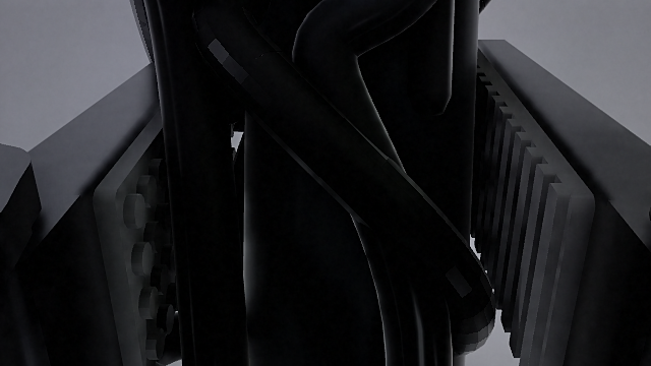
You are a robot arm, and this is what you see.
The camera depth at point [275, 334] is 3.1 inches.
In this image, the depth of the black cord at [220, 331] is roughly 2.3 inches.
Between point [286, 51] and the black cord at [220, 331], the distance is 1.4 inches.
